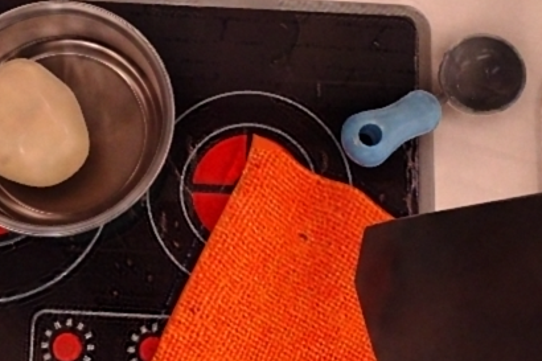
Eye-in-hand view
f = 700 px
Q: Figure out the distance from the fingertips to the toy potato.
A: 180 mm
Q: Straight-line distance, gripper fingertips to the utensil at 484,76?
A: 267 mm
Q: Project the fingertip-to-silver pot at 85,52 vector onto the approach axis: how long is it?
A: 214 mm
